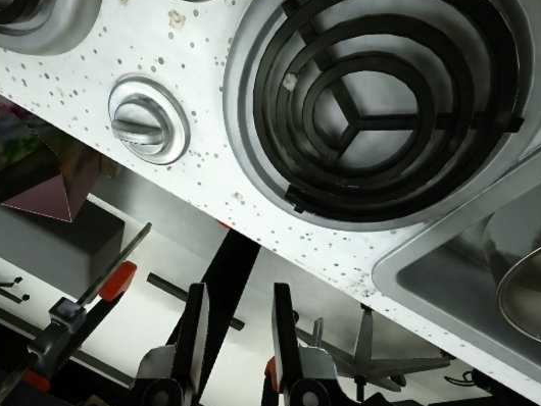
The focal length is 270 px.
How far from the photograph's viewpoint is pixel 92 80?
157 millimetres

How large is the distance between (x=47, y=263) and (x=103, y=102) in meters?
1.385

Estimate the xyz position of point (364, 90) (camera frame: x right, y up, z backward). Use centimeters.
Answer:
(4.0, 4.8, -12.1)

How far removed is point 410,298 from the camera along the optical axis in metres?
0.193

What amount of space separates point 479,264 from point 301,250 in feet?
0.548

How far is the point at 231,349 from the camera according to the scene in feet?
5.638

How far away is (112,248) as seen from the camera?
3.896 ft

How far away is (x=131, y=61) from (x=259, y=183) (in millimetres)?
97

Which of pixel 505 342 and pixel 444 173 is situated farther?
pixel 505 342

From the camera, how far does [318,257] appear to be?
0.196m

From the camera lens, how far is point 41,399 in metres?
0.197

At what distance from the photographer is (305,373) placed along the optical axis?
87 mm

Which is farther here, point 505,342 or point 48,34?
point 505,342

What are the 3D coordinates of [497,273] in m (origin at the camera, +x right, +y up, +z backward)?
(0.152, -0.049, -0.190)

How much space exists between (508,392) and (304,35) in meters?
1.417

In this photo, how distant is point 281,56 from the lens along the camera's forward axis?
0.121 metres

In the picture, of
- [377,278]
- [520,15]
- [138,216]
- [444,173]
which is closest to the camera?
[520,15]
